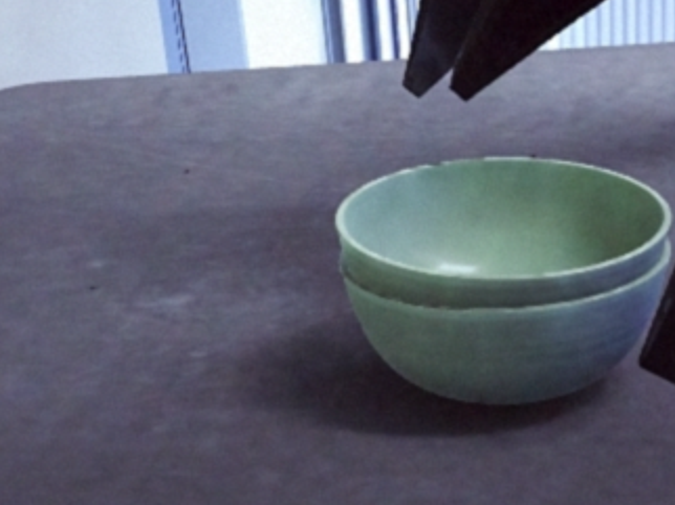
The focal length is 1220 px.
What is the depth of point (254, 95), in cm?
107.5
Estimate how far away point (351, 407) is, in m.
0.506
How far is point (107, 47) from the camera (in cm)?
156.9
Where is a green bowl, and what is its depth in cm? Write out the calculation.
Position in the image: (499, 340)
Endpoints: (363, 329), (649, 319)
Apparent size = √((649 − 363)² + (329 − 319)²) = 286 px
Physical size ≈ 11.0 cm
Distance from the camera = focal length × physical size / apparent size = 1220 × 11.0 / 286 = 46.9 cm
